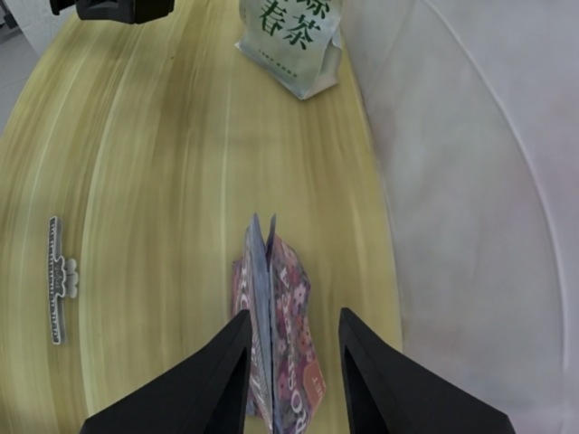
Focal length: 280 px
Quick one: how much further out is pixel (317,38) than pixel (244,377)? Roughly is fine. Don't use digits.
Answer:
eighteen centimetres
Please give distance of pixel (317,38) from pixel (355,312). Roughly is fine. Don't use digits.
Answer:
thirty centimetres
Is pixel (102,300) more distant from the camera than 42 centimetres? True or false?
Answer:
false
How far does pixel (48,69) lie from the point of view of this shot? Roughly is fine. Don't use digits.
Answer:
thirty-three centimetres
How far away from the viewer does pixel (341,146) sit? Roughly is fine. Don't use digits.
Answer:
thirty-three centimetres
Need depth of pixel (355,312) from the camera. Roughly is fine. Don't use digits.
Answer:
twenty-seven centimetres
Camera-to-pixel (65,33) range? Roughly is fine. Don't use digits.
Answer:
thirty-six centimetres
